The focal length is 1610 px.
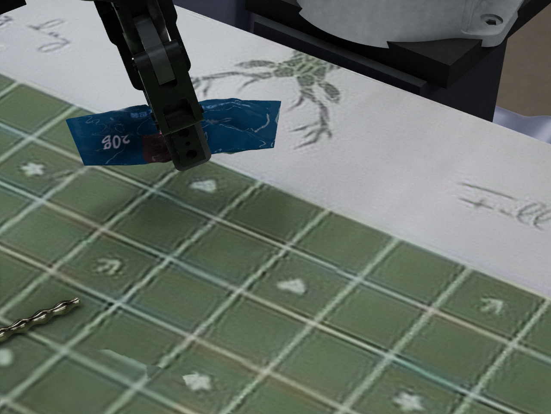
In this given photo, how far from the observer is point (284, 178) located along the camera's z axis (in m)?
1.01

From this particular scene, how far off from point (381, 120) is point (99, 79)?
0.19 metres

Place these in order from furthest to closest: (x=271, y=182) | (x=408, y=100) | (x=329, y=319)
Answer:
(x=408, y=100), (x=271, y=182), (x=329, y=319)

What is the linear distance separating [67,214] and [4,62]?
0.18 metres

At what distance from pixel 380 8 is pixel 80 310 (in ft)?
1.15

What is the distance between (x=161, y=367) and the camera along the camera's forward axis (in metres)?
0.86

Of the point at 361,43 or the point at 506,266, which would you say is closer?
the point at 506,266

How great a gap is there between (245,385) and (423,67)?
0.35 meters

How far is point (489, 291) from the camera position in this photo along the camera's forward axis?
93.4 cm

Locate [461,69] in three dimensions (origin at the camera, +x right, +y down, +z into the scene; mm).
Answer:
(130, -96, 1129)

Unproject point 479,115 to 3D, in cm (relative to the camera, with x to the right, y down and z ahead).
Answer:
(15.7, -7.1, 124.1)

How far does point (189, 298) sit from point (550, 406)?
20.8 cm

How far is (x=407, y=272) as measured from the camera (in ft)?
3.09

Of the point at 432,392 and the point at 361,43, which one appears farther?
the point at 361,43

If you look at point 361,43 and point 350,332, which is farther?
point 361,43

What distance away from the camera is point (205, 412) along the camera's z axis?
0.83m

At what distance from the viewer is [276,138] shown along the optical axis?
1.05 meters

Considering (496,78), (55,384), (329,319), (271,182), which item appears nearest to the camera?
(55,384)

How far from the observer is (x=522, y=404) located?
2.811 feet

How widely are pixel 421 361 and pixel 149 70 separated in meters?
0.22

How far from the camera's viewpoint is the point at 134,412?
0.83m

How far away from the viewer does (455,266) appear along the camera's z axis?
95.1 centimetres

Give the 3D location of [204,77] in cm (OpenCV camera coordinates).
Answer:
(-4.9, -8.9, 110.4)
